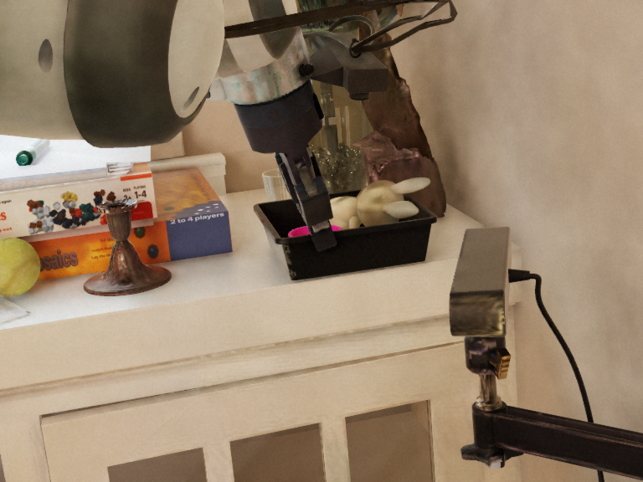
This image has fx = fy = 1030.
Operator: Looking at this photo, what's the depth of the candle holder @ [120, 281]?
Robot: About 1088 mm.
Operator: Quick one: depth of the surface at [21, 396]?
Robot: About 1052 mm.
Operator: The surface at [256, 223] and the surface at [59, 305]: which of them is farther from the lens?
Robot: The surface at [256, 223].
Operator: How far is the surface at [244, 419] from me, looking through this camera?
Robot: About 1101 mm.
